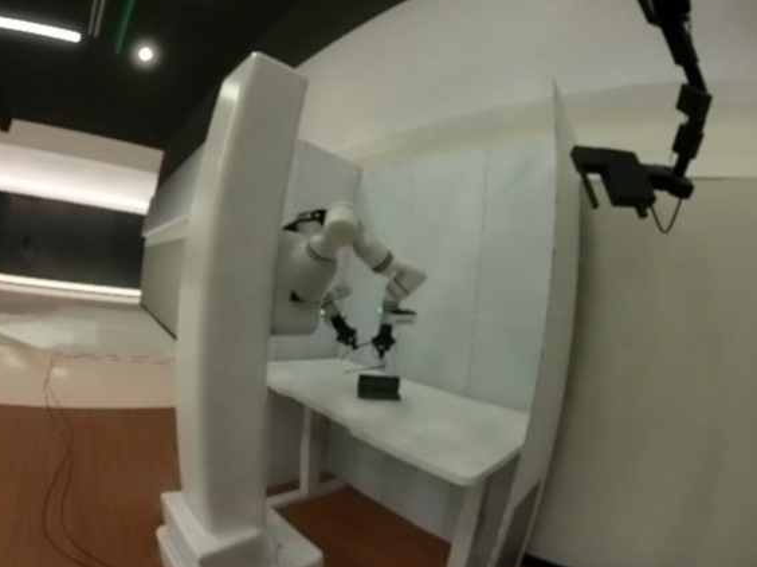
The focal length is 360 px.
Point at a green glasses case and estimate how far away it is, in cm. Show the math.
Position in the image: (365, 385)
Opposite edges: (357, 386), (399, 388)
Apparent size = √((399 - 357)² + (388 - 386)²) = 42 px
Real size ≈ 16.4 cm
Depth = focal length × real size / apparent size = 360 × 16.4 / 42 = 140.6 cm
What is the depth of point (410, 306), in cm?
165.8
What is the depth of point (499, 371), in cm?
131.6
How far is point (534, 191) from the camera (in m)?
1.28
